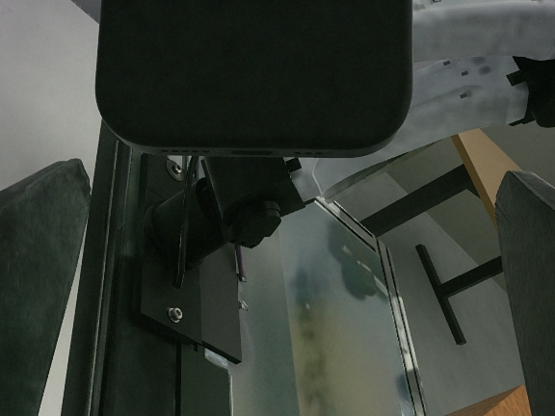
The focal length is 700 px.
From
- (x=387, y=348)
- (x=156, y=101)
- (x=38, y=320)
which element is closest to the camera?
(x=38, y=320)

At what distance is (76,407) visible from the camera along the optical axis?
489 mm

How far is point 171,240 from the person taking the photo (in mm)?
607

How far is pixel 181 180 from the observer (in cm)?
70.0

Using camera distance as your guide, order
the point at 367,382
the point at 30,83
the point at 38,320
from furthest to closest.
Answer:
1. the point at 367,382
2. the point at 30,83
3. the point at 38,320

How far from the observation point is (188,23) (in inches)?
6.54

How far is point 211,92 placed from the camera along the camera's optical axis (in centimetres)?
16.3

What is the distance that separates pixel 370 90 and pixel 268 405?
540 millimetres

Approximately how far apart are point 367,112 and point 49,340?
85mm

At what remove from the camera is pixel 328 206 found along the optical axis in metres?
1.035

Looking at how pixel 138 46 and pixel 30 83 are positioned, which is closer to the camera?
pixel 138 46

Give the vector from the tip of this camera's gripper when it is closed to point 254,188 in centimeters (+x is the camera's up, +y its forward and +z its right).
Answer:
(0.4, 40.2, -2.0)

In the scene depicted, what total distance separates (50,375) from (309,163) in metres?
0.243

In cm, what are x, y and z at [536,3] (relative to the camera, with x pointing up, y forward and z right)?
(13.4, 45.6, 16.9)

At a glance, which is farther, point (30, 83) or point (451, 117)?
point (30, 83)

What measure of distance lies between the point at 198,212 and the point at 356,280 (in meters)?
0.436

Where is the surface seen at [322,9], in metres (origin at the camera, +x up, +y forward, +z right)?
(0.047, 0.165, 0.011)

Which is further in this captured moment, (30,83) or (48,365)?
(30,83)

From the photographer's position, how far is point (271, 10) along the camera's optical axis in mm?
166

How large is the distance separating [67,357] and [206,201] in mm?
176

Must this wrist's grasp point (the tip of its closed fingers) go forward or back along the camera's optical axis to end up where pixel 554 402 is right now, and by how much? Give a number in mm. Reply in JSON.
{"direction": "back", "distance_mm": 23}

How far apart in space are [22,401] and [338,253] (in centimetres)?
85.5

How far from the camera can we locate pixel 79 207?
150 mm

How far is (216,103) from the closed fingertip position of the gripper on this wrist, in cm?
3.0

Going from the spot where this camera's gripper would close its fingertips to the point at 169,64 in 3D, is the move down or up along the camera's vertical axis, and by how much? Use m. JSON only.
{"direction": "up", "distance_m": 0.022}

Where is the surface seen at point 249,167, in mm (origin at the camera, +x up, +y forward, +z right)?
(32, 551, -22)

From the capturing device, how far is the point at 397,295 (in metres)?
1.099
